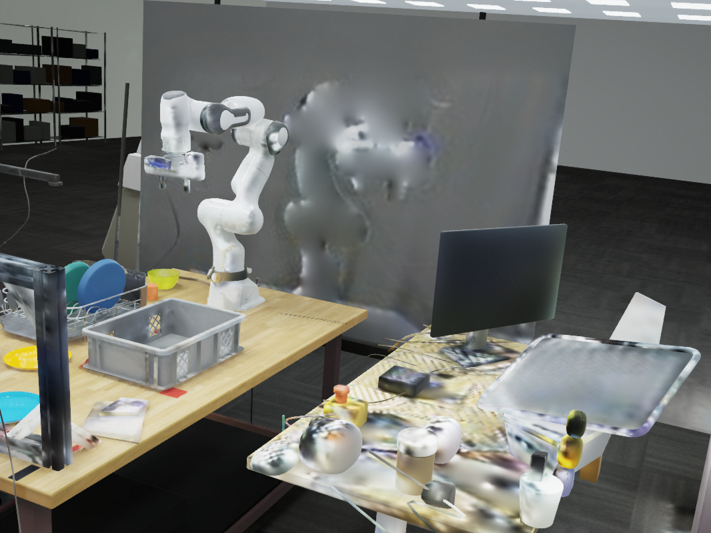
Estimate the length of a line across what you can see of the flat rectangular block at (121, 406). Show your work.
Actual span ≈ 9.9 cm
Edge pixels: (106, 406), (147, 406)
Span in pixels = 147 - 106 = 41 px
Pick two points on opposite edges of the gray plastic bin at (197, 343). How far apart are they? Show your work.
Actual span ≈ 45.8 cm
Edge pixels: (92, 370), (245, 316)
Span in pixels = √((245 - 92)² + (370 - 316)²) = 162 px
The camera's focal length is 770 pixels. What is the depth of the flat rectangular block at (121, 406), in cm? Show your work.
Distance = focal length · actual span / span in pixels = 770 · 9.9 / 41 = 185.9 cm
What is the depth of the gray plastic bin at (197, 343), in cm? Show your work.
Distance = focal length · actual span / span in pixels = 770 · 45.8 / 162 = 217.7 cm
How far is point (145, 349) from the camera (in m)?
2.050
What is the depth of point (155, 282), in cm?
292.4
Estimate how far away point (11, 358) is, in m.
2.194
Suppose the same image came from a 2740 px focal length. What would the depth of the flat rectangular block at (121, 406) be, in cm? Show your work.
Distance = focal length · actual span / span in pixels = 2740 · 9.9 / 41 = 661.6 cm
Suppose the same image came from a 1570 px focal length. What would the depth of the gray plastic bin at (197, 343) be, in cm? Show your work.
Distance = focal length · actual span / span in pixels = 1570 · 45.8 / 162 = 443.9 cm
